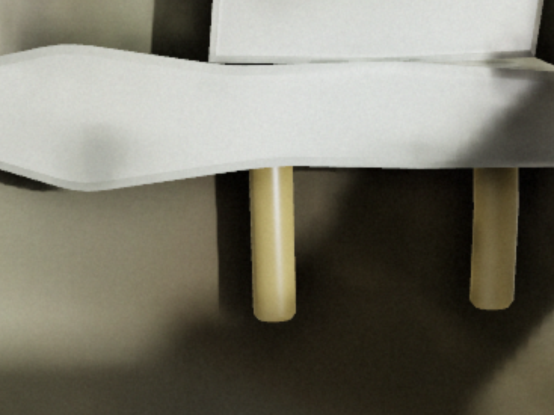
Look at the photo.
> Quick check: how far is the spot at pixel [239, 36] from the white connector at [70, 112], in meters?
Best guess: 0.015 meters.
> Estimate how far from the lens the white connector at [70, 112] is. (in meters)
It's roughly 0.089 meters from the lens.
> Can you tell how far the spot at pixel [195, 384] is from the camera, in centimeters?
10.7 centimeters.
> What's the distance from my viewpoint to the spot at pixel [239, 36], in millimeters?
The camera is 90 millimeters from the spot at pixel [239, 36].
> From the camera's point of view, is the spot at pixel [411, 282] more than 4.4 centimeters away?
yes
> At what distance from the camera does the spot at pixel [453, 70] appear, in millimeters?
Roughly 91 millimeters.
